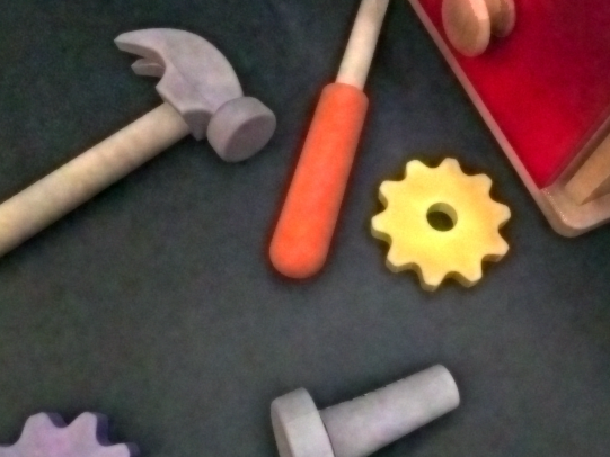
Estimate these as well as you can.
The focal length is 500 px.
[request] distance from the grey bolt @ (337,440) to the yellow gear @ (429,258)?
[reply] 68 mm
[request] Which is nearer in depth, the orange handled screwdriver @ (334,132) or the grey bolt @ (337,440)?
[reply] The grey bolt
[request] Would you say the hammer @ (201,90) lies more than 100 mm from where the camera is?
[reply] Yes
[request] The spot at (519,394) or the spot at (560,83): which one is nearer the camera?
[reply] The spot at (560,83)
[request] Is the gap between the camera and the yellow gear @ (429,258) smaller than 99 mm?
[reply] No
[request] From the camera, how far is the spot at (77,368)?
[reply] 192 mm
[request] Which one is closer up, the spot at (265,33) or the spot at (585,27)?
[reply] The spot at (585,27)
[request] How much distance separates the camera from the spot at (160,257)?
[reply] 204 mm
